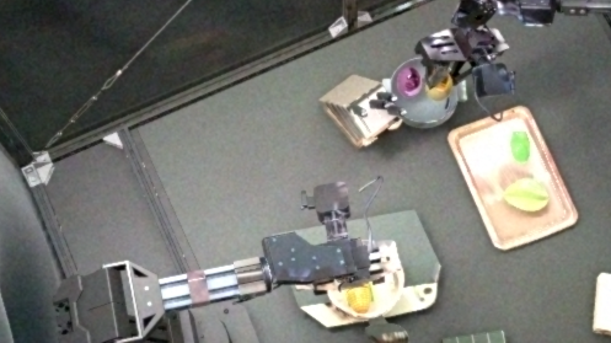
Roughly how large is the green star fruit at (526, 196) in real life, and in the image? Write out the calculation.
Actual size ≈ 6.0 cm
Edges: (513, 183), (539, 209)
Size in the image = √((539 - 513)² + (209 - 183)²) = 37 px
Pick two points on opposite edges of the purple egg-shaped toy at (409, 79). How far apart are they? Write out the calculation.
Actual size ≈ 5.5 cm
Edges: (409, 66), (409, 98)
Size in the image = 98 - 66 = 32 px
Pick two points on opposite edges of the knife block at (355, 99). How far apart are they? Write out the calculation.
Actual size ≈ 10.7 cm
Edges: (342, 82), (379, 132)
Size in the image = √((379 - 342)² + (132 - 82)²) = 62 px
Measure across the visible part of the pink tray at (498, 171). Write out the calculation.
Actual size ≈ 15.0 cm
Edges: (472, 195), (553, 159)
Size in the image = √((553 - 472)² + (195 - 159)²) = 89 px
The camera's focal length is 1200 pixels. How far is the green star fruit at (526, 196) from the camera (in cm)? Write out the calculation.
Depth = focal length · actual size / size in the image = 1200 · 6.0 / 37 = 194.6 cm
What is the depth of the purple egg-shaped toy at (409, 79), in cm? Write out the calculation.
Depth = focal length · actual size / size in the image = 1200 · 5.5 / 32 = 206.2 cm
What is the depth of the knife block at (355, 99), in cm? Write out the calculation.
Depth = focal length · actual size / size in the image = 1200 · 10.7 / 62 = 207.1 cm
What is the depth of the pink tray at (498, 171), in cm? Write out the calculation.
Depth = focal length · actual size / size in the image = 1200 · 15.0 / 89 = 202.2 cm
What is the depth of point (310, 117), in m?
2.05
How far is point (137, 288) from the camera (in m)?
1.49
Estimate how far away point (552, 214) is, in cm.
198.2
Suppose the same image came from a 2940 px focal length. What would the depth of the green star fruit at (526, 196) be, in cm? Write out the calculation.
Depth = focal length · actual size / size in the image = 2940 · 6.0 / 37 = 476.8 cm
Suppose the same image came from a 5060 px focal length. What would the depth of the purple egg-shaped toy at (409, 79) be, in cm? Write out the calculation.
Depth = focal length · actual size / size in the image = 5060 · 5.5 / 32 = 869.7 cm
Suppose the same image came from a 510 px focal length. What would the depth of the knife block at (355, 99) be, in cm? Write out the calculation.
Depth = focal length · actual size / size in the image = 510 · 10.7 / 62 = 88.0 cm
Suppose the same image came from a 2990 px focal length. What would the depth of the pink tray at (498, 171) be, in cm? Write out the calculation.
Depth = focal length · actual size / size in the image = 2990 · 15.0 / 89 = 503.9 cm
